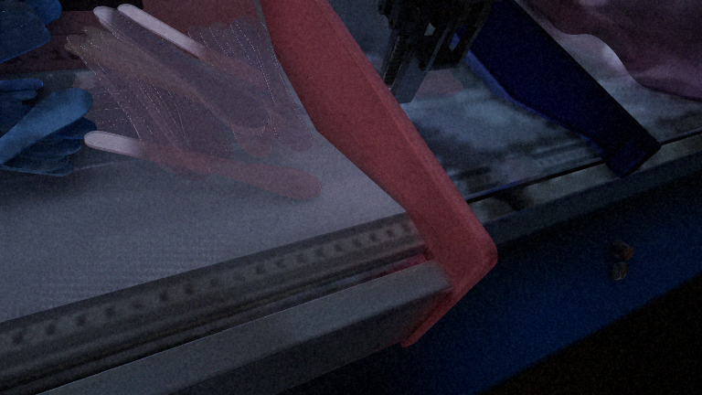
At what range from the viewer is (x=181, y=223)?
0.223 metres

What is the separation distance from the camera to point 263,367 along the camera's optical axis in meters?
0.189

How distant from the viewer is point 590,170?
1.279 feet

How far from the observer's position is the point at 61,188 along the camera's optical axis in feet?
0.789

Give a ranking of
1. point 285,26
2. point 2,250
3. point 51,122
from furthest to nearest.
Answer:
point 285,26 > point 51,122 > point 2,250

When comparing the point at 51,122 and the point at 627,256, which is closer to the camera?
the point at 51,122

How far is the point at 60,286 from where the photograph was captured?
182 millimetres

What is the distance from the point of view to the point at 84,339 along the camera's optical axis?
0.169 metres

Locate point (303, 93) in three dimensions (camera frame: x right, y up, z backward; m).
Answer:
(-0.035, 0.075, -0.332)

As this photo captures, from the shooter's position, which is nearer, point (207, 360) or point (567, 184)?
point (207, 360)

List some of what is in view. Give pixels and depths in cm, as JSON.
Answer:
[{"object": "blue spatula", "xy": [59, 105], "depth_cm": 24.2}, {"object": "pink end board", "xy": [323, 61], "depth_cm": 29.3}, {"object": "navy board", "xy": [551, 90], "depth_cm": 43.2}]

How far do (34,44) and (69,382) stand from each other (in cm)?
17.8

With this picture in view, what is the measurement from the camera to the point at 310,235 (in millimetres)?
222

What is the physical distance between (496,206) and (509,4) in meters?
0.233

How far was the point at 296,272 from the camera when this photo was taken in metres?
0.208

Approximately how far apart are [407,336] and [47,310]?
0.183 metres

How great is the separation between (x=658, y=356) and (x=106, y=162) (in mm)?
1355

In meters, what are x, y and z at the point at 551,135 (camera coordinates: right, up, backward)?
(0.182, 0.056, -0.419)
